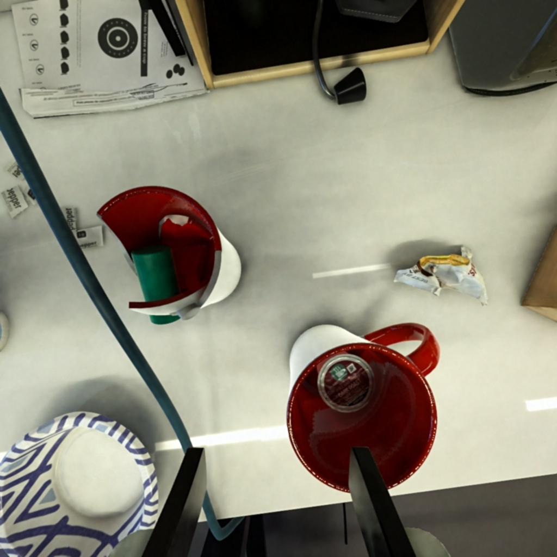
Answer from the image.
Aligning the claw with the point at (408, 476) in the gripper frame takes 8 centimetres right and 4 centimetres down.
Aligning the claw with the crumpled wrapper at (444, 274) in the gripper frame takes 16 centimetres right and 6 centimetres up.
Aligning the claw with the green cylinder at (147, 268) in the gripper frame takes 10 centimetres left and 8 centimetres up.
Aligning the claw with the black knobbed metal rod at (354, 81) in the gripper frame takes 8 centimetres right and 26 centimetres up.
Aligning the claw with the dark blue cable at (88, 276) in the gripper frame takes 12 centimetres left and 8 centimetres up.
